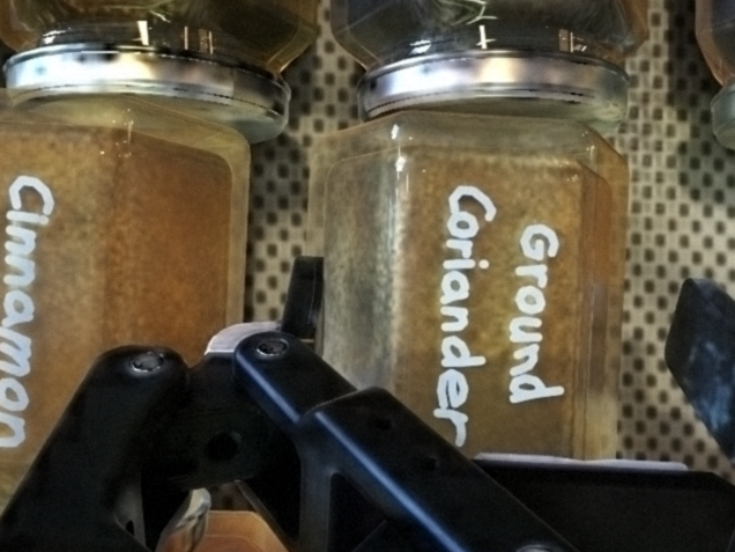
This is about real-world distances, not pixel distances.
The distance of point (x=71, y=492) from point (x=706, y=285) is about 0.128m.
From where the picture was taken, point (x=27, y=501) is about 0.084m away.
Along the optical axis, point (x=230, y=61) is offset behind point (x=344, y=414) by 0.058m.
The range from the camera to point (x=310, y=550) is 0.105m.
